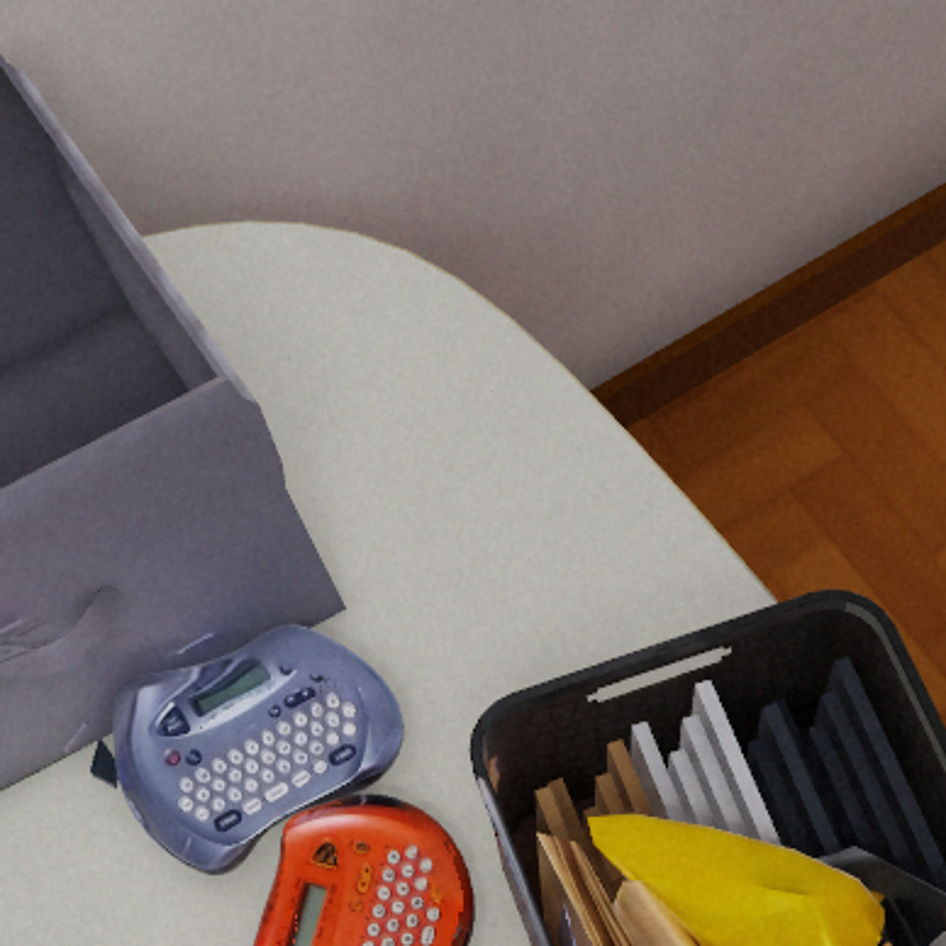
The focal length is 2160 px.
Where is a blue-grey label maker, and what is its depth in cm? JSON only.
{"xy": [193, 722], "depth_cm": 123.0}
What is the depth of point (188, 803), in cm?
121.6
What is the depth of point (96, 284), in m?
1.385
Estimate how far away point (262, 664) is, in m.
1.237
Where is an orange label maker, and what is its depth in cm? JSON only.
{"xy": [357, 942], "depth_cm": 117.1}
